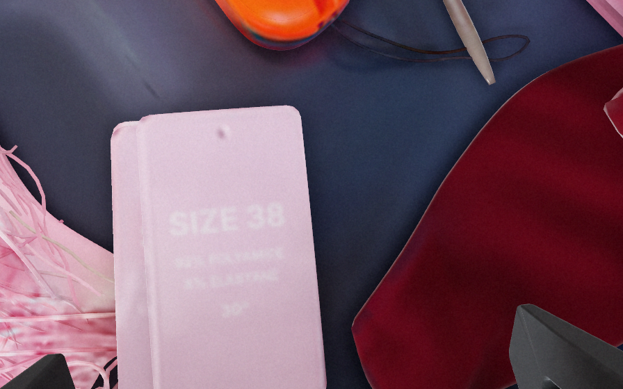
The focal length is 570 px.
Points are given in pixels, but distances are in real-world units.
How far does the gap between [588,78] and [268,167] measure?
0.370 feet

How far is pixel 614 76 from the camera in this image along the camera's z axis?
190mm

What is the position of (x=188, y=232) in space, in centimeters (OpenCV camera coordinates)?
(-3.5, 1.1, 16.4)

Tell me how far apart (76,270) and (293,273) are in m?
0.07

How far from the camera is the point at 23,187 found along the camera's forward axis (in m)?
0.19

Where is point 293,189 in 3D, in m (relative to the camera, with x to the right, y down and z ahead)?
(-0.005, -0.001, 0.168)

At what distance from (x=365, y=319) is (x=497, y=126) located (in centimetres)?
7.9

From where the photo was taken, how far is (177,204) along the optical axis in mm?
165

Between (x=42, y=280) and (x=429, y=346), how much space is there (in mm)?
119

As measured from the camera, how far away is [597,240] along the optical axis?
0.19m

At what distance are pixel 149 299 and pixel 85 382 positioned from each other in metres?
0.04

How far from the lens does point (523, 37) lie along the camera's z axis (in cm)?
21.2

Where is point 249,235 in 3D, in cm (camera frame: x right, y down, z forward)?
(-1.8, 1.2, 16.5)

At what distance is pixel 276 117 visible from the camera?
0.558ft

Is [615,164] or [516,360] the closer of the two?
[516,360]

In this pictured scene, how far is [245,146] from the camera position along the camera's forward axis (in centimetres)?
16.8

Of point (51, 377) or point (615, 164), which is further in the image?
point (615, 164)

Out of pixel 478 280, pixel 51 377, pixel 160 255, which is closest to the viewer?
pixel 51 377

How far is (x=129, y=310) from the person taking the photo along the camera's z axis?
16.2 centimetres

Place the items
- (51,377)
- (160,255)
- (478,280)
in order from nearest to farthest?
(51,377)
(160,255)
(478,280)

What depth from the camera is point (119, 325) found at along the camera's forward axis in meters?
0.16

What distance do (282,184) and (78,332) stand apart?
7.8cm

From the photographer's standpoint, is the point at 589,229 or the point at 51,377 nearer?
the point at 51,377
